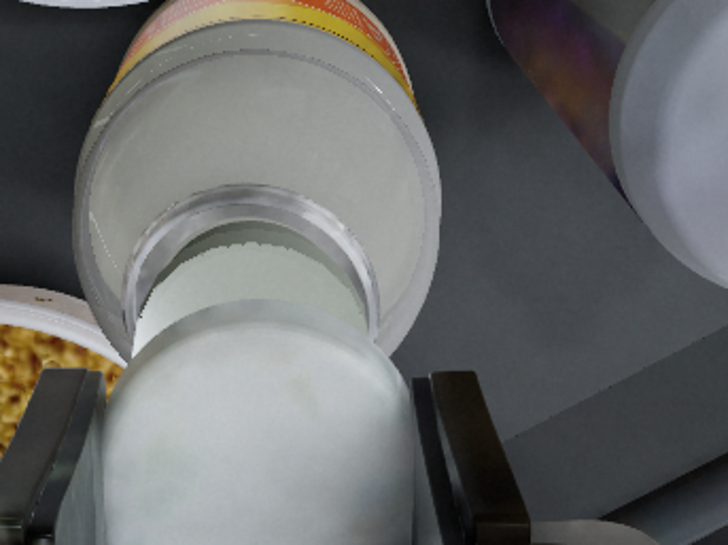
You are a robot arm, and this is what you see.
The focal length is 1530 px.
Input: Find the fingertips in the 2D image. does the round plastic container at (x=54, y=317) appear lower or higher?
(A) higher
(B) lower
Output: (A)
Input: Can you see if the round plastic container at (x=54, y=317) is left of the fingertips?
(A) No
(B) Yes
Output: (B)
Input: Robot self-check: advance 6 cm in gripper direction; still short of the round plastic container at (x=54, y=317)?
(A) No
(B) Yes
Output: (B)
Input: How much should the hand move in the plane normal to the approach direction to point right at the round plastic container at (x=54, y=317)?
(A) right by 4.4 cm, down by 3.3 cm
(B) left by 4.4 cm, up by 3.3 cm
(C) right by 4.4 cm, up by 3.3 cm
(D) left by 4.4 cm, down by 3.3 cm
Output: (D)
